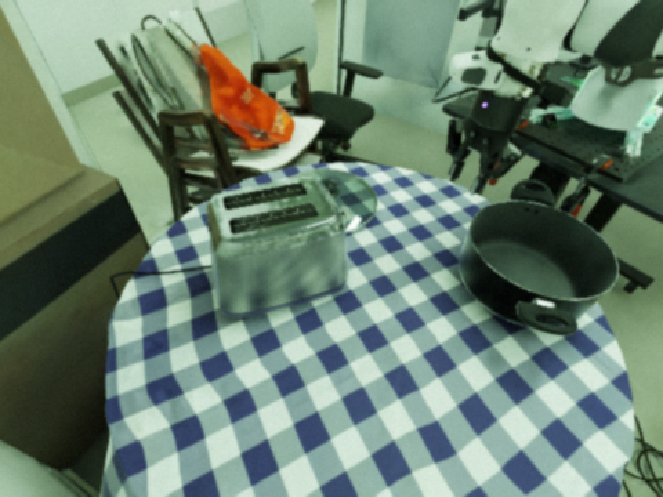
> The orange bag located at (x=261, y=122) — depth? Use a full sentence.
The estimated depth of the orange bag located at (x=261, y=122) from the camera is 1.426m.
> The black cooking pot located at (x=533, y=285) — depth? Use a full sentence.
The estimated depth of the black cooking pot located at (x=533, y=285) from the camera is 0.733m.
> The silver toaster located at (x=287, y=236) — depth? Use a full sentence.
The estimated depth of the silver toaster located at (x=287, y=236) from the camera is 0.549m.
> Pixel (x=167, y=242) — depth? Use a full sentence.
The estimated depth of pixel (x=167, y=242) from the camera is 0.780m.
> Pixel (x=28, y=390) — depth? Use a full sentence.
The estimated depth of pixel (x=28, y=390) from the camera is 0.893m.
> Pixel (x=354, y=257) — depth? Use a full sentence.
The estimated depth of pixel (x=354, y=257) from the camera is 0.770m.
> Say the depth of pixel (x=623, y=280). Use a full sentence.
From the viewpoint of this photo, pixel (x=623, y=280) is 1.749m away.
> Pixel (x=127, y=57) nearer to the lens than pixel (x=300, y=24)? Reply YES or NO.
YES.
